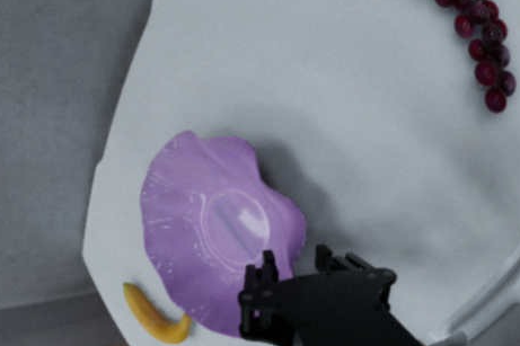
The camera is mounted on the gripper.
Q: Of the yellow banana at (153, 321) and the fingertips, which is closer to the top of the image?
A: The fingertips.
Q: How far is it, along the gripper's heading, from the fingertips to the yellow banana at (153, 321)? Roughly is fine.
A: 18 cm.
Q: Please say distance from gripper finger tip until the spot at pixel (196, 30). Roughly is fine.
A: 30 cm.
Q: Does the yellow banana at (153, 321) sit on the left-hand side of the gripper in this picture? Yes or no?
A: Yes.
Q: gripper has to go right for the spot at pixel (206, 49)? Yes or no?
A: No.
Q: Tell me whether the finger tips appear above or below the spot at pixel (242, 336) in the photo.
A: Above.
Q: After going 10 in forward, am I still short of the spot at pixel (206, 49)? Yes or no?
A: No.
